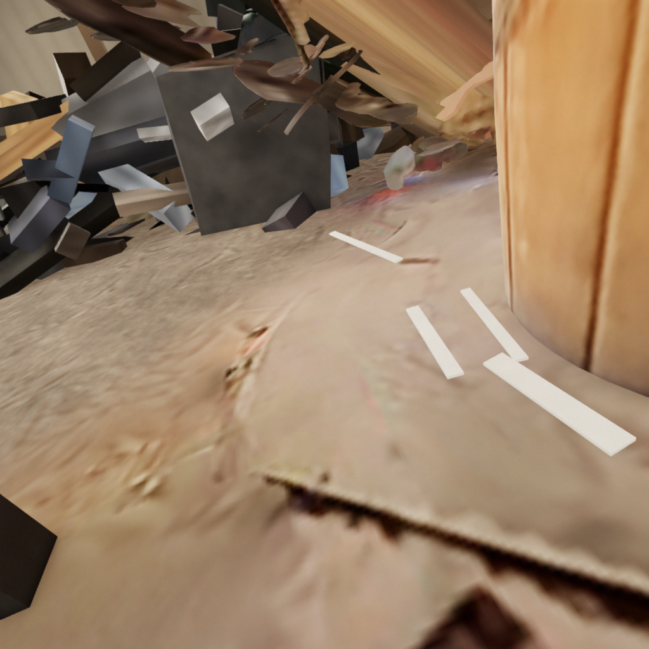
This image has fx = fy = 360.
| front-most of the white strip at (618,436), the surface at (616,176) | The surface at (616,176) |
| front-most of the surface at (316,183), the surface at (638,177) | The surface at (638,177) |
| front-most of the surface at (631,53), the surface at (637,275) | The surface at (631,53) |
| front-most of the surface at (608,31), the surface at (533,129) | The surface at (608,31) |
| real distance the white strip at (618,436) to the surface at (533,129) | 16.8 cm |
